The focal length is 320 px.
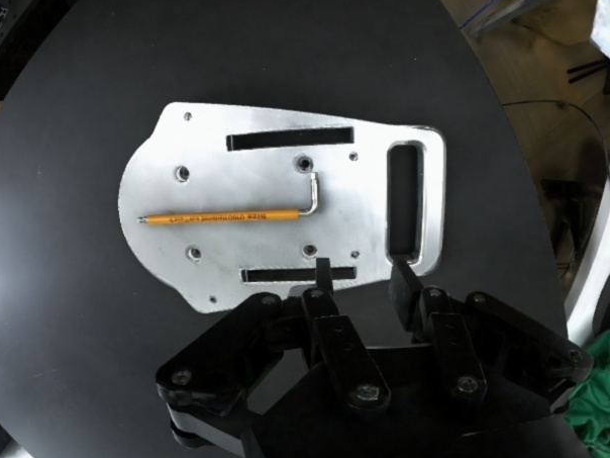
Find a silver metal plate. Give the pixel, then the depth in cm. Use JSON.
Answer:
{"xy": [179, 145], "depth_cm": 23.8}

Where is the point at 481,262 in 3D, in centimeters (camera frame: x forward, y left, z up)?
(27.7, -17.0, -3.3)

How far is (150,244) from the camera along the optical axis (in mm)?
265

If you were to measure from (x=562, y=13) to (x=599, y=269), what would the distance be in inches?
34.28

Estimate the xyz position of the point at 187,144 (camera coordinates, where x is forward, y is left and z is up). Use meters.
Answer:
(0.237, 0.094, 0.067)

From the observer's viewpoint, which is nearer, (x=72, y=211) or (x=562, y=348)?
(x=562, y=348)

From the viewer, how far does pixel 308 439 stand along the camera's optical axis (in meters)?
0.06

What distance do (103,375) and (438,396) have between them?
17.91 inches

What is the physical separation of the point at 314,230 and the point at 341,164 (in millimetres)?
56

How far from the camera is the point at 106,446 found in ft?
1.39

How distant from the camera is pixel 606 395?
9.82 inches

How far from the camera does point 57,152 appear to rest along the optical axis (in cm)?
26.4

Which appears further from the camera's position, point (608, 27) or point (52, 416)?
point (52, 416)

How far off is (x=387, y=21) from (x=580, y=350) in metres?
0.26

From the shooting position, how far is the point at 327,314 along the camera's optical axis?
0.354 feet

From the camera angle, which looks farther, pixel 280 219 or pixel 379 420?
pixel 280 219

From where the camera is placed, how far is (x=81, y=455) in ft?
1.50

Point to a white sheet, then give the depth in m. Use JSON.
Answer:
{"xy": [600, 36], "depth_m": 0.219}

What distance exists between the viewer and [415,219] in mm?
268
